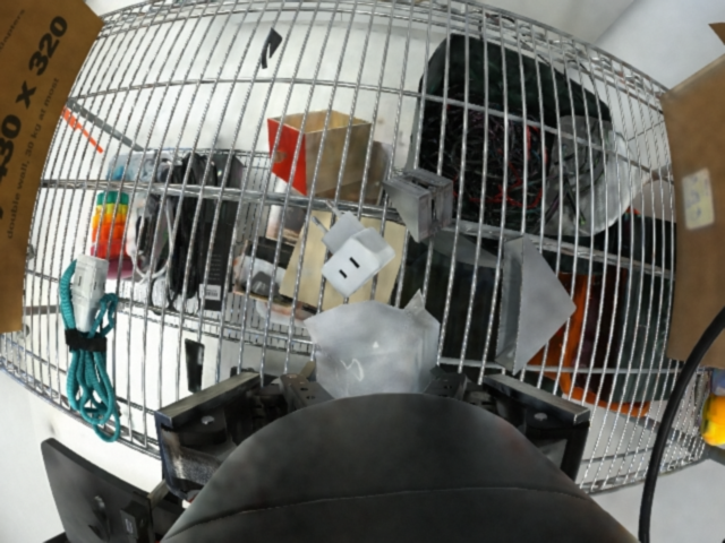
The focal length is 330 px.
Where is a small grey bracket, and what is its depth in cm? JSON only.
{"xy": [440, 187], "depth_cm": 22.9}
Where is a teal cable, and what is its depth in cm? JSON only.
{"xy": [82, 295], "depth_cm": 21.0}
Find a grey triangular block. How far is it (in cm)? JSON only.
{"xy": [542, 316], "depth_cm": 21.6}
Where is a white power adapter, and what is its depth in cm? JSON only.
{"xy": [350, 263], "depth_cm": 21.8}
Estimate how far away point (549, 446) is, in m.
0.08
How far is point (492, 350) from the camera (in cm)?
56.4
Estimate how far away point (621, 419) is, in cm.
54.7
